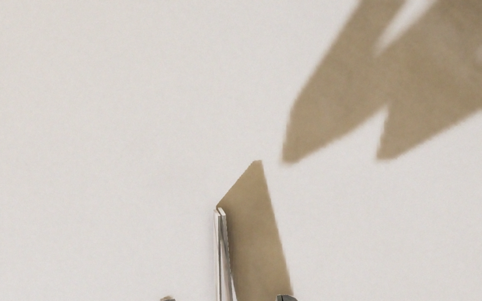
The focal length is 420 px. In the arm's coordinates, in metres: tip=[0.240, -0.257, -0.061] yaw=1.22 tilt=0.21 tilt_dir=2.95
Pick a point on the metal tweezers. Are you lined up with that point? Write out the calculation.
Metal tweezers: at (219, 221)
Spot straight below the gripper: (224, 273)
Gap right in the picture ≈ -0.001 m
Gap up in the picture ≈ 0.017 m
Picture right, in the arm's axes = (cos(yaw), sin(yaw)) = (cos(1.22), sin(1.22)) = (0.344, 0.939)
Picture up, in the arm's axes = (-sin(yaw), cos(yaw)) = (-0.939, 0.344)
Move = gap right · picture right + gap up · picture up = -0.001 · (0.344, 0.939) + 0.017 · (-0.939, 0.344) = (-0.016, 0.005) m
New position = tip + move = (0.240, -0.257) + (-0.016, 0.005) = (0.224, -0.252) m
Distance to move = √((-0.016)² + 0.005²) = 0.017 m
Lined up (within 0.02 m)? 0.017 < 0.02, so yes
